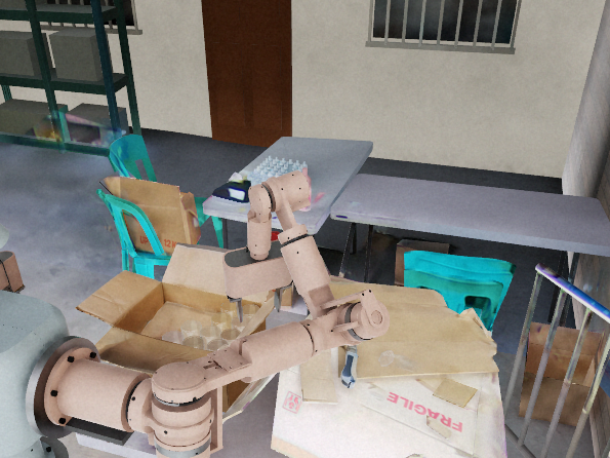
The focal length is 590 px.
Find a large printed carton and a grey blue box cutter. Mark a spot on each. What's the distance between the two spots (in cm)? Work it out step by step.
Large printed carton: pixel (381, 450), depth ≈ 130.8 cm
Grey blue box cutter: pixel (352, 358), depth ≈ 143.3 cm
Gap in the image plane ≈ 19.5 cm
Depth gap = 143.3 - 130.8 = 12.5 cm
Distance = sqrt(gap in the image plane^2 + depth gap^2) = sqrt(19.5^2 + 12.5^2) = 23.2 cm
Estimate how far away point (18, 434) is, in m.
0.96
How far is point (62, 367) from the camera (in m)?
0.93
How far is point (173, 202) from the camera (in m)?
2.91
